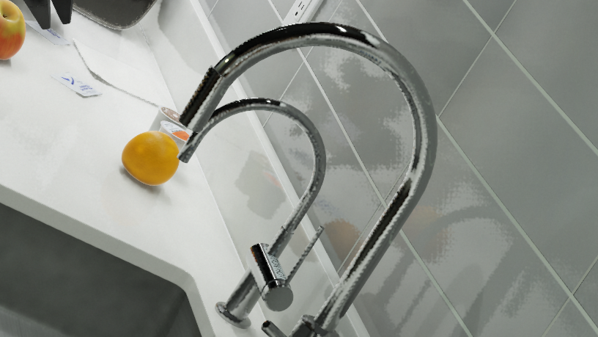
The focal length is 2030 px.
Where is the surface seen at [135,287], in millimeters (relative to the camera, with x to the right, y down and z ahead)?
(-179, 130, 2222)

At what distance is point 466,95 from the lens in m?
2.081

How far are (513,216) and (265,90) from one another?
2.385ft

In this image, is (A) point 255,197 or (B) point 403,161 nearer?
(B) point 403,161

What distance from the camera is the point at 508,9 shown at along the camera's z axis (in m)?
2.083

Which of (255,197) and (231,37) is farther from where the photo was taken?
(231,37)

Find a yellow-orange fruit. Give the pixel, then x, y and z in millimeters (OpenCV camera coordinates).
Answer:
(143,156), at (-183, -14, 2382)

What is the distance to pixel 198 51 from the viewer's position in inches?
109.95

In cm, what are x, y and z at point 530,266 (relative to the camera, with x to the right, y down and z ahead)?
(20.9, 8.8, 182.8)

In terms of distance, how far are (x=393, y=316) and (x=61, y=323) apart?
411mm

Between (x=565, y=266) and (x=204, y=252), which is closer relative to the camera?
(x=565, y=266)

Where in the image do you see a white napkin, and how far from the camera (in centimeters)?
(124, 73), 278.1 centimeters

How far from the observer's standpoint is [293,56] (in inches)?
99.72

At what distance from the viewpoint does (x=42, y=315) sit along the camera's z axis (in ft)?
7.253

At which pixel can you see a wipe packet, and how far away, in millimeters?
(58,40), 2739 millimeters

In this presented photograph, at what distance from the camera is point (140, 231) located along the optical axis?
2252 millimetres

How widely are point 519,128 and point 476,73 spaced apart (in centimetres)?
14.4

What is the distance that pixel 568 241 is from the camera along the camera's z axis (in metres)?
1.793

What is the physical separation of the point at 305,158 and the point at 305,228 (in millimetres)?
144

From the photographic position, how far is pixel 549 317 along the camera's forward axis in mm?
1764
